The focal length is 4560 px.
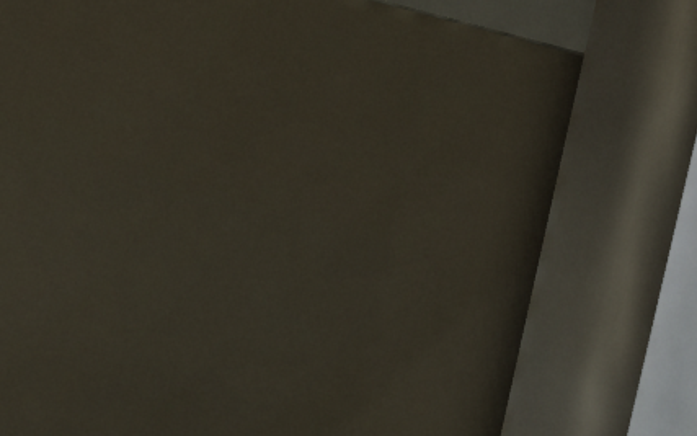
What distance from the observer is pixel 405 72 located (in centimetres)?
72.3

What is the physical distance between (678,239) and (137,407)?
100mm

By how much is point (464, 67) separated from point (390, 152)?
0.76 inches

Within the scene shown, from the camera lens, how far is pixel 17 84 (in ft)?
2.432

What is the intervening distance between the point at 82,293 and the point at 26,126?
2.9 cm

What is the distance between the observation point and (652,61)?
2.286 feet

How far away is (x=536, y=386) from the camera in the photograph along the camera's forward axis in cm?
71.8

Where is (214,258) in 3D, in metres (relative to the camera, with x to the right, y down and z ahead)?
(-0.022, 0.007, 0.742)

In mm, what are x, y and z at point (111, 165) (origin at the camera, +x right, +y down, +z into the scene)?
(-38, -8, 742)

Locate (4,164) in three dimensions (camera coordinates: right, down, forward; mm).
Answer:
(-56, -9, 747)

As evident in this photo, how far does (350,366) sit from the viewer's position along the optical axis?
742mm

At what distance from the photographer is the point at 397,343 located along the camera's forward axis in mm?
738

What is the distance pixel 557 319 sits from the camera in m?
0.714

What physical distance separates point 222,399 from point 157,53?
59mm

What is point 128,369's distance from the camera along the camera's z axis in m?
0.752

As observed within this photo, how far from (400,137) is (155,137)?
0.041 meters

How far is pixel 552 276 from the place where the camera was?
2.336 ft

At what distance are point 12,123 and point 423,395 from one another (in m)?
0.080
